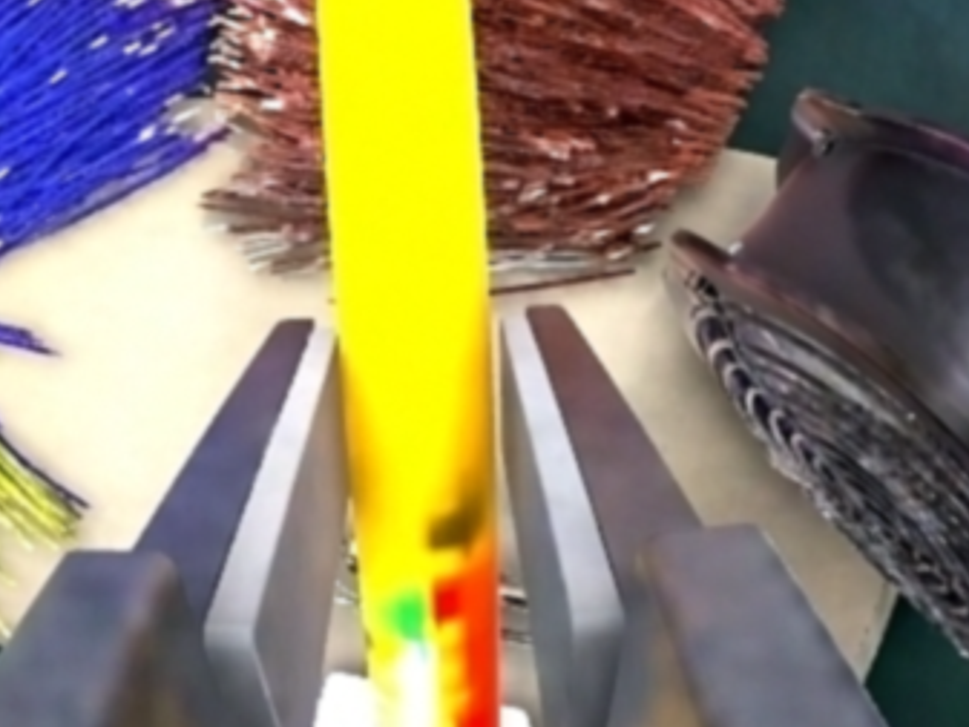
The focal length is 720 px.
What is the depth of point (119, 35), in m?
0.192
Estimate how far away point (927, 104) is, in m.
0.202
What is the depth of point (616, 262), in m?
0.214
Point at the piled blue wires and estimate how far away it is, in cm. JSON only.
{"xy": [104, 38], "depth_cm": 18.9}
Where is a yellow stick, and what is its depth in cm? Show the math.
Pixel: (429, 320)
Endpoints: (342, 395), (494, 385)
Apparent span = sqrt((494 - 342)^2 + (395 - 385)^2) = 152 px
Actual span: about 1.6 cm
Depth = focal length * actual span / apparent span = 720 * 1.6 / 152 = 7.6 cm
